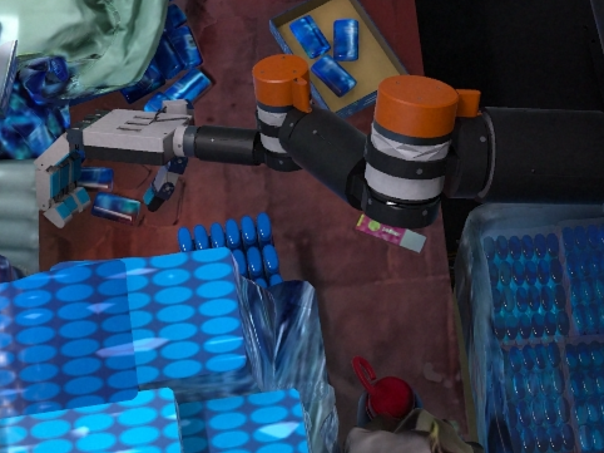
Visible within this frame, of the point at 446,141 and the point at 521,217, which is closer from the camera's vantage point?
the point at 446,141

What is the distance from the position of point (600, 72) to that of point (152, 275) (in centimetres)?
133.3

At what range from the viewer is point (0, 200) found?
6.762ft

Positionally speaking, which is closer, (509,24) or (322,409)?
(322,409)

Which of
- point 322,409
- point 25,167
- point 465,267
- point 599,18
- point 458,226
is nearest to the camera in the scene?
point 322,409

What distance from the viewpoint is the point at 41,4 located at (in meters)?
2.062

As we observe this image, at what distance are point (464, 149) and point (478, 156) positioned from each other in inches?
0.67

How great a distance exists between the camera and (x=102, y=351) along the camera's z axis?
1455 mm

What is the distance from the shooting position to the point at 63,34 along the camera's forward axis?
6.803 feet

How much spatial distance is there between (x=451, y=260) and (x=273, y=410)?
1.147 metres

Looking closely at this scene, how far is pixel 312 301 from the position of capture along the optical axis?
1.674 metres

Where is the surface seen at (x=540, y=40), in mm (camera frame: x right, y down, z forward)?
(406, -315, 2654)

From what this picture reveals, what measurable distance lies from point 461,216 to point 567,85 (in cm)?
30.1

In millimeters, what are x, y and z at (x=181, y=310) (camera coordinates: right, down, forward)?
(-114, 79, 1470)

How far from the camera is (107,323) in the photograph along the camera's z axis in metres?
1.465

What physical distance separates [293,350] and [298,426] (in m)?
0.177

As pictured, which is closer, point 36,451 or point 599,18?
point 36,451

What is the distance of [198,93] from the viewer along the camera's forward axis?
7.273 feet

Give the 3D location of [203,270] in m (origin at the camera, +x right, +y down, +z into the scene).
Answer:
(-0.094, 0.042, 1.485)

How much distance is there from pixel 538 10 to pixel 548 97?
0.166 meters

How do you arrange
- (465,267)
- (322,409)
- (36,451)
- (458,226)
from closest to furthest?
(36,451) → (322,409) → (465,267) → (458,226)

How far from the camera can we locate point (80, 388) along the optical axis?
4.730ft

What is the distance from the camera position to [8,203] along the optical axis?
2.060m
